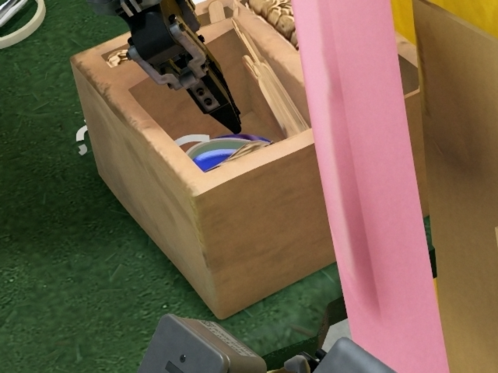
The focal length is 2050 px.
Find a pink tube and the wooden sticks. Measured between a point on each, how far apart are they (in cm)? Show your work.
Pink tube: pixel (398, 277), depth ≈ 130.3 cm
Wooden sticks: pixel (272, 92), depth ≈ 140.2 cm
Offset in the image plane ≈ 14.7 cm
Depth offset = 140.2 − 130.3 = 9.9 cm
Total distance = √(offset in the image plane² + depth offset²) = √(14.7² + 9.9²) = 17.7 cm
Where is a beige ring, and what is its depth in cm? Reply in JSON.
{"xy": [36, 20], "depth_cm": 165.3}
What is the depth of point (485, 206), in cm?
131.1
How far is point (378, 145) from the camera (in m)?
1.26
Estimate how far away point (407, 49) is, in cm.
137.9
